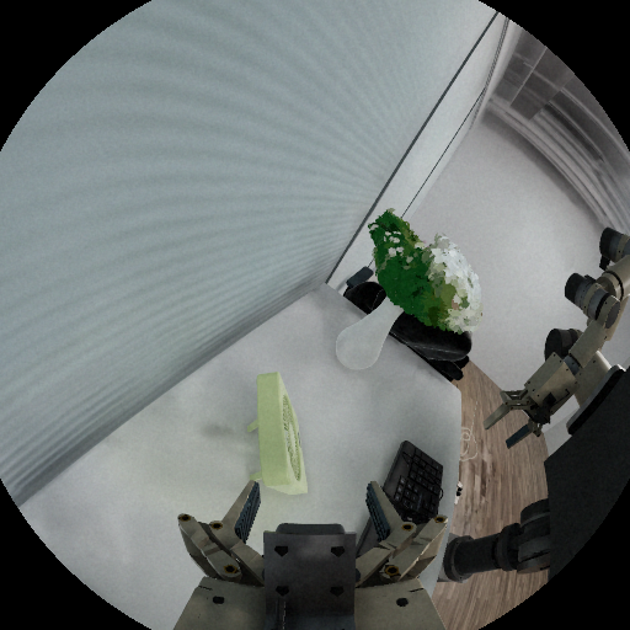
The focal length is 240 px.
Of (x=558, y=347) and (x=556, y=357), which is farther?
(x=558, y=347)

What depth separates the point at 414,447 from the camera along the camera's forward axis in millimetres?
429

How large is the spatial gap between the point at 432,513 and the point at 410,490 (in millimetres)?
80

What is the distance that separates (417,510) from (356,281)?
110.9 centimetres

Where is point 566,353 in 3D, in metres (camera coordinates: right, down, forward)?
(0.633, 0.097, 0.374)

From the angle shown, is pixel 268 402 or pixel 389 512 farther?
pixel 268 402

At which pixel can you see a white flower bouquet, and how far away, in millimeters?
[428, 273], 369 millimeters

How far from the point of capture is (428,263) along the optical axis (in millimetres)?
368

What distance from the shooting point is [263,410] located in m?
0.242

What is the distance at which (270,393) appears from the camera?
257 millimetres

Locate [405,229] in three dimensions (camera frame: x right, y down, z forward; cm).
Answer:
(19.7, -18.7, 48.6)

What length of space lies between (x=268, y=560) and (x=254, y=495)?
9.9 centimetres

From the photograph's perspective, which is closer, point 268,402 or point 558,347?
point 268,402

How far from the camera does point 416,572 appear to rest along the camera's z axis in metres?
0.067

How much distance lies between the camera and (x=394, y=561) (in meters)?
0.061

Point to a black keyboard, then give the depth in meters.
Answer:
(421, 486), 0.362 meters

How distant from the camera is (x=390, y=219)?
1.652 feet

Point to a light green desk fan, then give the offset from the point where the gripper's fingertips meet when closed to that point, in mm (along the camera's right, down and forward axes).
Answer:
(273,396), offset (-43, -42, 98)

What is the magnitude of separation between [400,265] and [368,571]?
41.2cm

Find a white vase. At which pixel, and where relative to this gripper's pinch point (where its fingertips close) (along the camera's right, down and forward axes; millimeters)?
[366, 337], offset (107, -84, 340)

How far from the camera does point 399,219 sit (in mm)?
497
